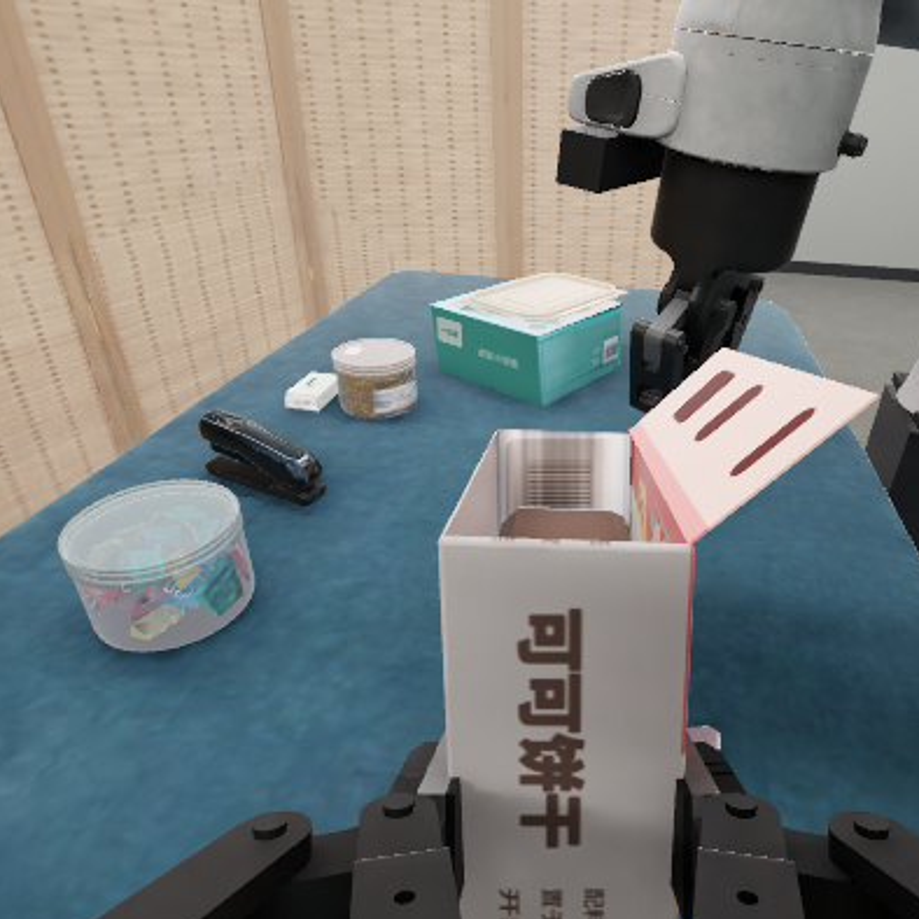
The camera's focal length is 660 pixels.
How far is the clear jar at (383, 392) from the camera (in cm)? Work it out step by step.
Physical span ≈ 8.1 cm
Opposite edges: (338, 395), (417, 390)
Span in pixels = √((417 - 338)² + (395 - 390)²) = 79 px
Distance = focal length × physical span / span in pixels = 660 × 8.1 / 79 = 67.7 cm
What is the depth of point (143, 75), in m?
1.085
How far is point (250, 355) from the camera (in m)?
1.413
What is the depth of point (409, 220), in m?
1.477
